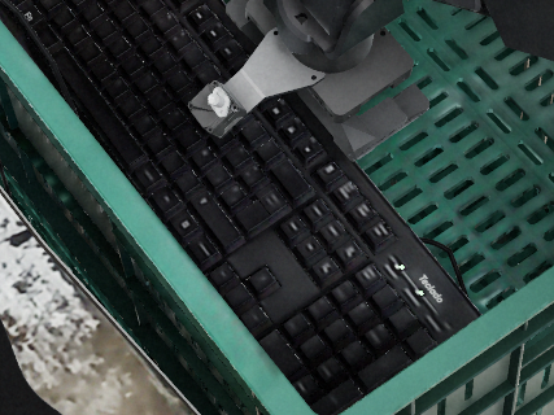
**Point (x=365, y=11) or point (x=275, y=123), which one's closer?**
The closer one is point (x=365, y=11).

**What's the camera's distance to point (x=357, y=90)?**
Maybe 1090 millimeters.

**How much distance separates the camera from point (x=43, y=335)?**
I'd estimate 981 millimeters.

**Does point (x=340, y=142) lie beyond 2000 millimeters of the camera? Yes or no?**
no

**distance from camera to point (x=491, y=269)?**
Looks like 1150 millimeters.

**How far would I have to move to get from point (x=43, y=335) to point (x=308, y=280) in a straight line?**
Close to 211 millimeters.

